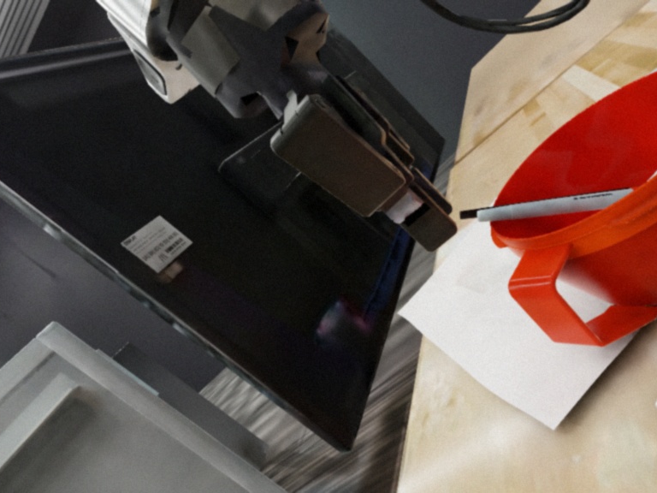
nearer the camera? the surface at (x=570, y=172) or the surface at (x=0, y=402)
Answer:
The surface at (x=570, y=172).
I'm wondering how far the surface at (x=0, y=402) is from the surface at (x=505, y=310).
Answer:
40.0 inches.
What's the camera depth reading for the surface at (x=91, y=383)?
Answer:
36.0 inches.
Is the surface at (x=78, y=453) or is the surface at (x=535, y=201) the farther one from the camera?
Answer:
The surface at (x=78, y=453).
